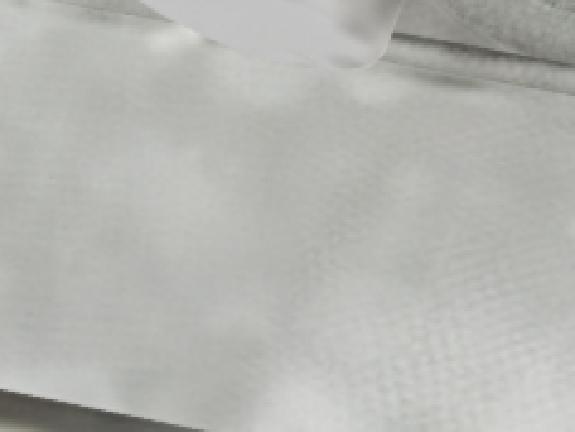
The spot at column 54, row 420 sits 686 mm from the camera.
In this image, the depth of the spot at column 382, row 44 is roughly 570 mm.
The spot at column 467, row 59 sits 789 mm from the camera.
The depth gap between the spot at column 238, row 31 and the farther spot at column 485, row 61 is 208 mm.
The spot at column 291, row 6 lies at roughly 563 mm from the camera.
